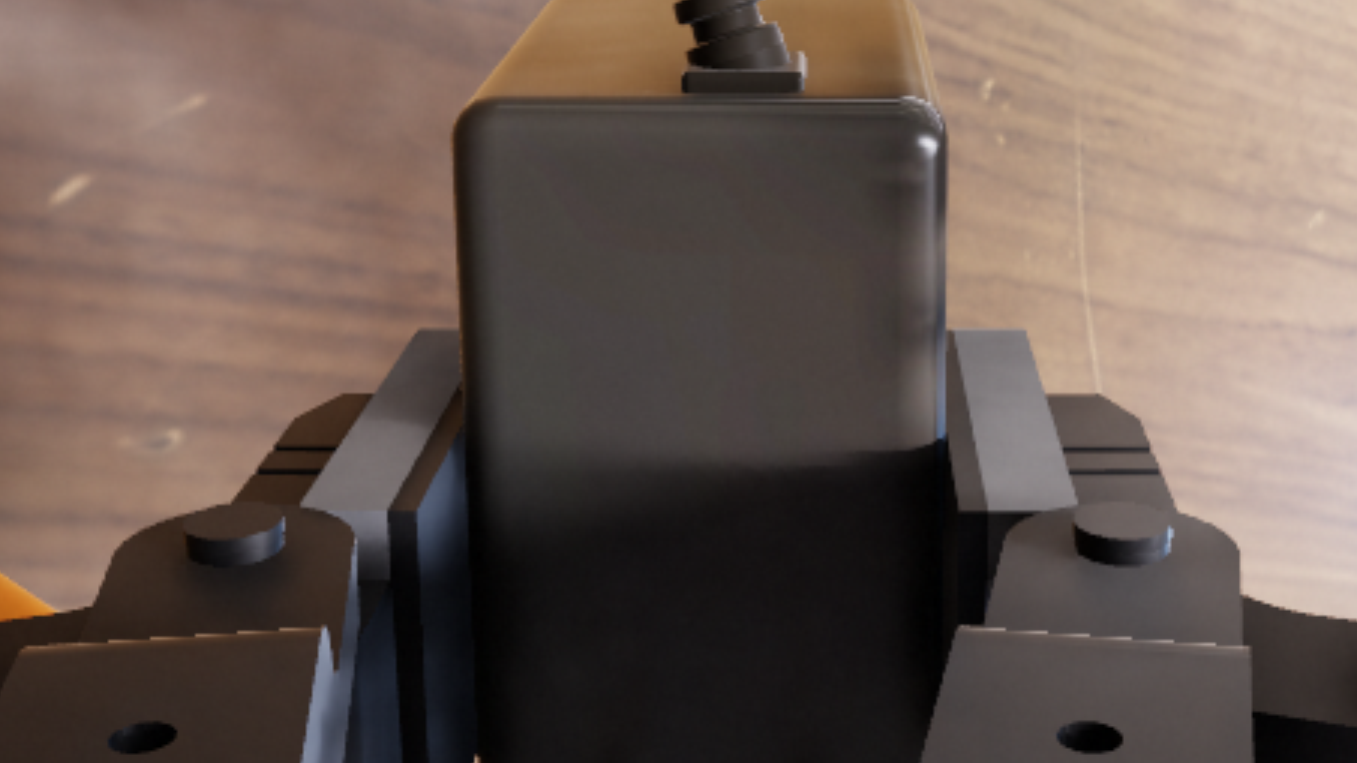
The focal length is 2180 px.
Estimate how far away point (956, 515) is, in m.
0.121
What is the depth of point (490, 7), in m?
0.302
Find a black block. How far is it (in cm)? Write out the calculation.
Pixel: (773, 157)
Opposite edges: (462, 366), (945, 366)
Size in pixels = 945 - 462 = 483 px
Actual size ≈ 2.8 cm
Distance = focal length · actual size / size in pixels = 2180 · 2.8 / 483 = 12.6 cm
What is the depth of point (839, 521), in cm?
13.0
